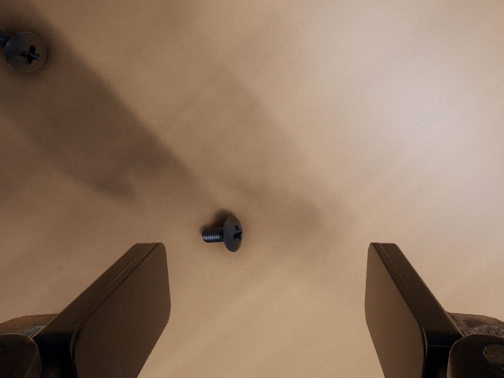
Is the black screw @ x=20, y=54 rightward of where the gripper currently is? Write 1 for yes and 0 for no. 0
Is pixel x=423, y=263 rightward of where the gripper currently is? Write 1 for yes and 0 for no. 1
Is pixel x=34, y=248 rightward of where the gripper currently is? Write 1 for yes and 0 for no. 0
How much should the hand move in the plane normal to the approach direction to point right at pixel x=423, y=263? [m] right: 0.066 metres, down: 0.027 metres
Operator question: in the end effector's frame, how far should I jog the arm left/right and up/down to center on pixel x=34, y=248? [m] left: 0.109 metres, down: 0.020 metres
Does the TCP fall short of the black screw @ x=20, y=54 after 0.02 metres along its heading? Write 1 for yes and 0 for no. 1
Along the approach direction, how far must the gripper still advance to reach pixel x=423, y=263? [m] 0.059 metres
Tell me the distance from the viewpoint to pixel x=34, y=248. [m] 0.155 metres
